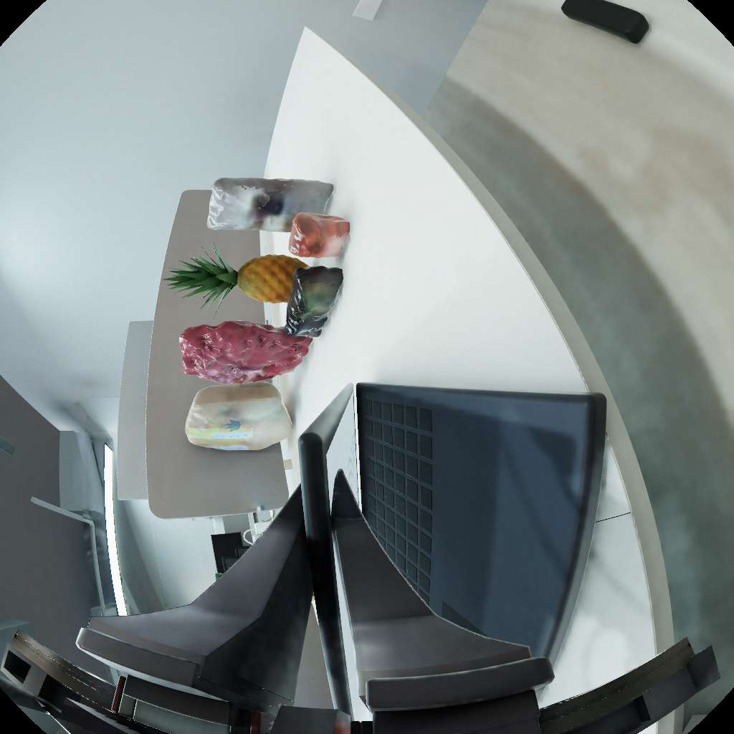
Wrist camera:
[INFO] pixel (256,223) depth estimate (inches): 16.9
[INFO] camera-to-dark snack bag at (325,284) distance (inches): 15.3
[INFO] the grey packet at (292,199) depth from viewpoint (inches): 16.1
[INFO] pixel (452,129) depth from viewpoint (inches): 47.8
